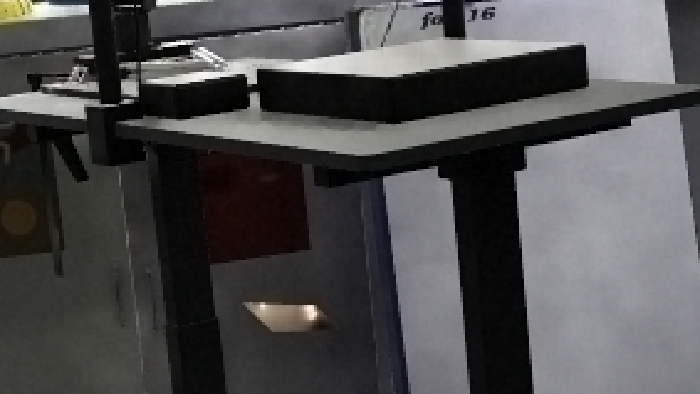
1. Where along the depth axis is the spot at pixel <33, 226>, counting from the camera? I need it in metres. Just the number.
3.57
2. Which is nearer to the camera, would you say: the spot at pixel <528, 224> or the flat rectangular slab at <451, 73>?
flat rectangular slab at <451, 73>
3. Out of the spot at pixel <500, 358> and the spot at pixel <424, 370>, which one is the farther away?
spot at pixel <424, 370>
